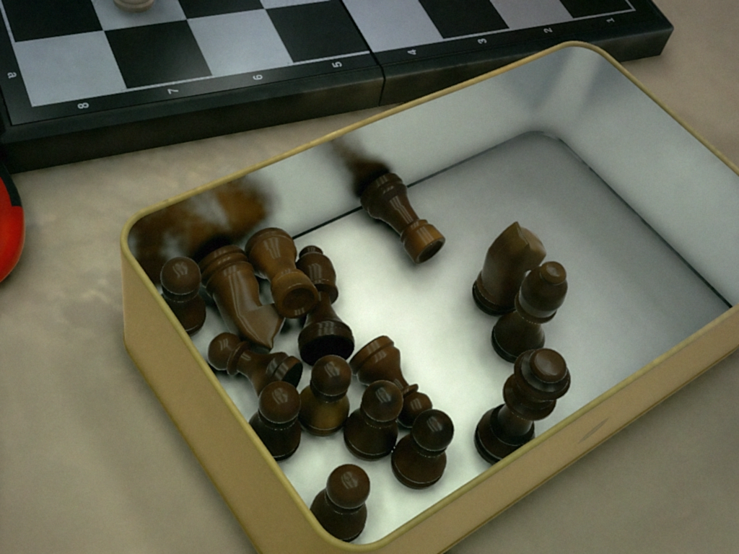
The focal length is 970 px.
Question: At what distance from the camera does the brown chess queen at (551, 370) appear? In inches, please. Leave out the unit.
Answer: 10

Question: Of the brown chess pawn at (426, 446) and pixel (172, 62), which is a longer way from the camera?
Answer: pixel (172, 62)

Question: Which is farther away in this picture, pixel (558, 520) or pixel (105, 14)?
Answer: pixel (105, 14)

